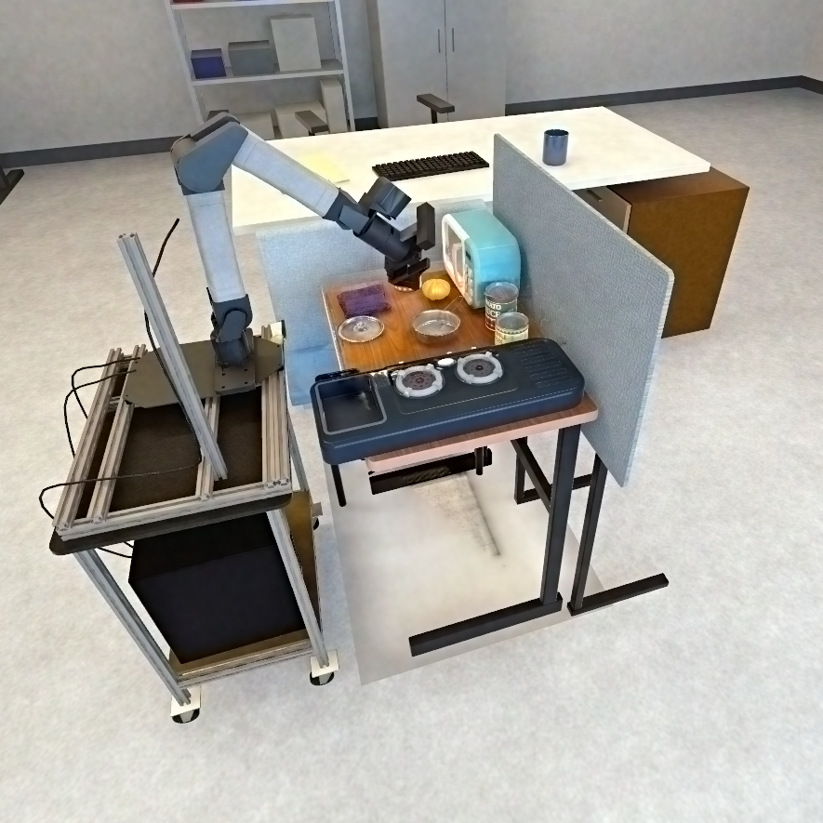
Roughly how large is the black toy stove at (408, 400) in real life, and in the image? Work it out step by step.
Physical size ~ 46.5 cm
Edge pixels: (315, 422), (573, 363)
Size in the image = sqrt((573 - 315)**2 + (422 - 363)**2) = 265 px
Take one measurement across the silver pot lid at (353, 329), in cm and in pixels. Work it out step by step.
Physical size ~ 9.9 cm
Edge pixels: (336, 329), (383, 329)
Size in the image = 383 - 336 = 47 px
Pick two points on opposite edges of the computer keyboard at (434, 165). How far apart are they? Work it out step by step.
Physical size ~ 35.5 cm
Edge pixels: (375, 174), (483, 159)
Size in the image = sqrt((483 - 375)**2 + (174 - 159)**2) = 109 px
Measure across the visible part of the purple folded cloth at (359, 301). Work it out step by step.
Physical size ~ 10.0 cm
Edge pixels: (340, 306), (384, 296)
Size in the image = sqrt((384 - 340)**2 + (306 - 296)**2) = 45 px
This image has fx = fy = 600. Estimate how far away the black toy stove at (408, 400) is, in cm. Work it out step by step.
Distance = focal length * physical size / size in the image = 600 * 46.5 / 265 = 105.3 cm
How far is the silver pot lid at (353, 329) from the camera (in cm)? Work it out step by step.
Distance = focal length * physical size / size in the image = 600 * 9.9 / 47 = 126.4 cm
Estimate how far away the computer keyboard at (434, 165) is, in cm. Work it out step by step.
Distance = focal length * physical size / size in the image = 600 * 35.5 / 109 = 195.4 cm
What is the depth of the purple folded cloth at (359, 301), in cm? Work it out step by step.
Distance = focal length * physical size / size in the image = 600 * 10.0 / 45 = 133.3 cm
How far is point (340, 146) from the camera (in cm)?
213.0
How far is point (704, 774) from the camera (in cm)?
120.8
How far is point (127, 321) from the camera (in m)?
2.572
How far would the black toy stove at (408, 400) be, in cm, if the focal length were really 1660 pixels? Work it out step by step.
Distance = focal length * physical size / size in the image = 1660 * 46.5 / 265 = 291.3 cm
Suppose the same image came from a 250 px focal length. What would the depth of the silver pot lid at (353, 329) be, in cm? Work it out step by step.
Distance = focal length * physical size / size in the image = 250 * 9.9 / 47 = 52.7 cm
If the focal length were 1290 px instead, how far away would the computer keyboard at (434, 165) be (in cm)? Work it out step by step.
Distance = focal length * physical size / size in the image = 1290 * 35.5 / 109 = 420.1 cm
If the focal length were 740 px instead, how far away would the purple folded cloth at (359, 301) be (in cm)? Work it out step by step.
Distance = focal length * physical size / size in the image = 740 * 10.0 / 45 = 164.4 cm
